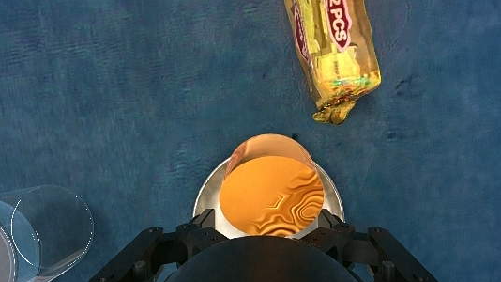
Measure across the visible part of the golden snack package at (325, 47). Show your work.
Real size ~ 6.3 cm
Edges: (297, 53), (372, 38)
Size in pixels = sqrt((372 - 297)**2 + (53 - 38)**2) = 76 px
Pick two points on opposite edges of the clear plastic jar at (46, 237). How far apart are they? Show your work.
Real size ~ 7.8 cm
Edges: (28, 188), (61, 274)
Size in pixels = sqrt((61 - 28)**2 + (274 - 188)**2) = 92 px
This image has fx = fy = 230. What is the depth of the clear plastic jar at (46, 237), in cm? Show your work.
Depth = focal length * real size / size in pixels = 230 * 7.8 / 92 = 19.5 cm
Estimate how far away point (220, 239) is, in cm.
11.4
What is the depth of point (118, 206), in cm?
21.8
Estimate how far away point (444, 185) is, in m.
0.218
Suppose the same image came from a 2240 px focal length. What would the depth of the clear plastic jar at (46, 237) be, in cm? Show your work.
Depth = focal length * real size / size in pixels = 2240 * 7.8 / 92 = 189.9 cm
